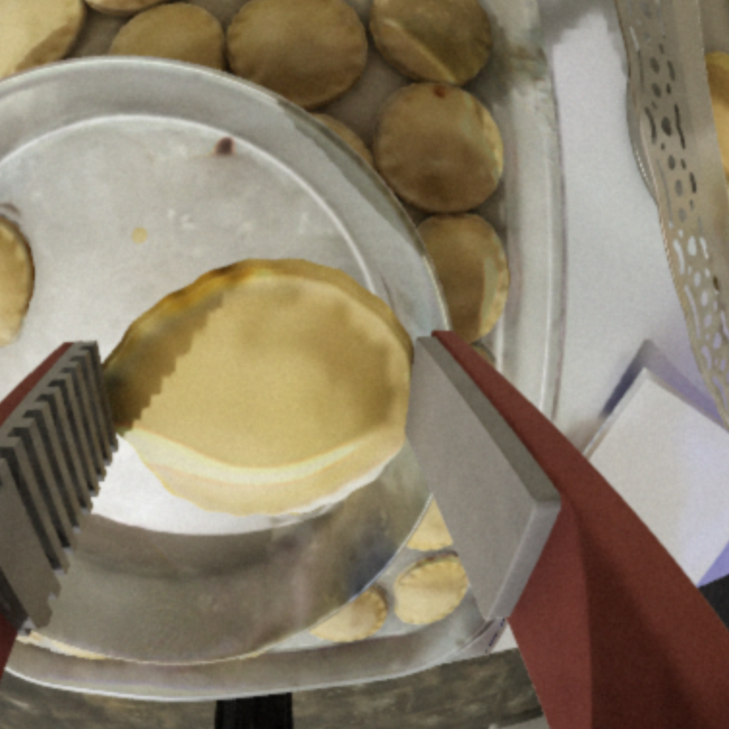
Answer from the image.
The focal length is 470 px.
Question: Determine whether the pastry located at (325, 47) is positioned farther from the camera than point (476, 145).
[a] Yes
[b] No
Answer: b

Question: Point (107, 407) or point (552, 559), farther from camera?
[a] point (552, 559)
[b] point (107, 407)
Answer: b

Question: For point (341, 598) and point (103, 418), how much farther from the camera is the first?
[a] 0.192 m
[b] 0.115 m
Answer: b

